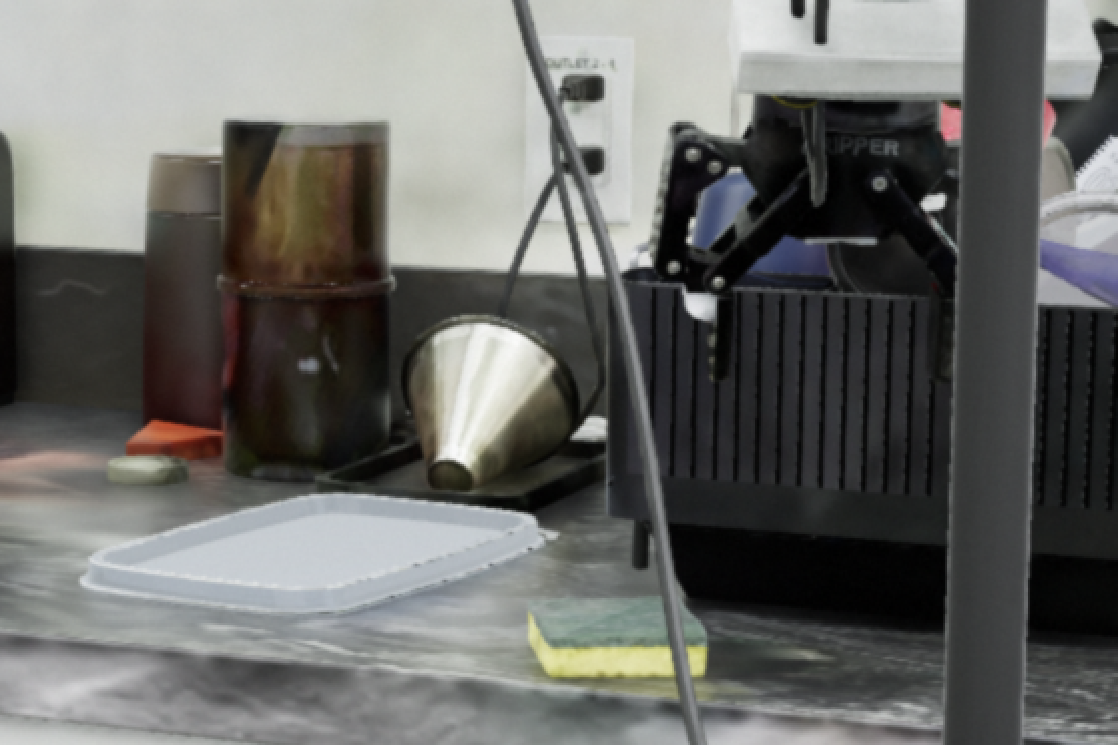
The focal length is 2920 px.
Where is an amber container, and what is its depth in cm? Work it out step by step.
Pixel: (302, 211)
Opposite edges: (306, 114), (306, 299)
Apparent size = 299 - 114 = 185 px
Physical size: about 10.7 cm
Distance from the camera = focal length * physical size / apparent size = 2920 * 10.7 / 185 = 168.9 cm
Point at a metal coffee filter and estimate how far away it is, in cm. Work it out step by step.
Pixel: (472, 384)
Opposite edges: (413, 418), (571, 373)
Apparent size = sqrt((571 - 413)^2 + (418 - 373)^2) = 164 px
Physical size: about 9.4 cm
Distance from the camera = focal length * physical size / apparent size = 2920 * 9.4 / 164 = 167.4 cm
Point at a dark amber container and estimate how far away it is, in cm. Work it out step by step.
Pixel: (326, 418)
Opposite edges: (306, 299), (306, 481)
Apparent size = 481 - 299 = 182 px
Physical size: about 10.6 cm
Distance from the camera = focal length * physical size / apparent size = 2920 * 10.6 / 182 = 170.1 cm
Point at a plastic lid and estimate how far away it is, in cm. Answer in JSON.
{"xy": [398, 553], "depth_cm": 149.3}
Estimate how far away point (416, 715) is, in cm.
126.9
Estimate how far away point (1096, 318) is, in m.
1.277
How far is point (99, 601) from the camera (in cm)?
139.5
